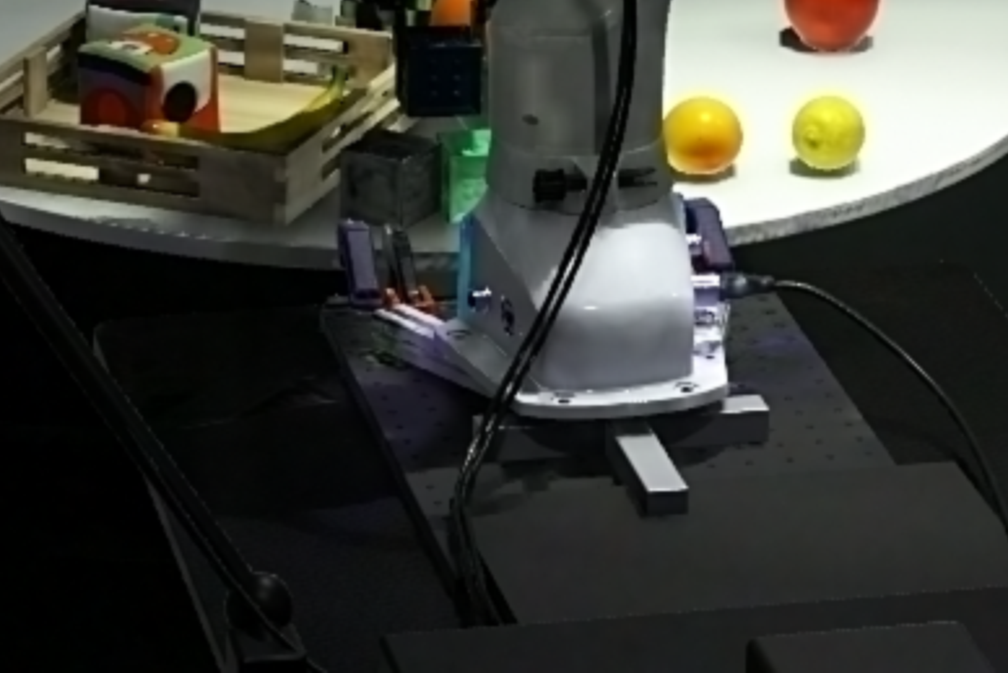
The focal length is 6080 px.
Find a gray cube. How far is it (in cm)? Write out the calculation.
Location: (411, 196)
Endpoints: (340, 177), (441, 177)
Span in the image = 441 - 340 = 101 px
Physical span ≈ 7.5 cm
Distance = focal length × physical span / span in the image = 6080 × 7.5 / 101 = 451.5 cm
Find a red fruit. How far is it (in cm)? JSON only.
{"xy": [819, 3], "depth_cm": 475.2}
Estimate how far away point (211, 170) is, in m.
4.40
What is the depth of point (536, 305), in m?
3.79
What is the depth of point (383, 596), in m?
3.62
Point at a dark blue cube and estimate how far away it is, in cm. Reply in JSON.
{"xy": [442, 89], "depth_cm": 434.8}
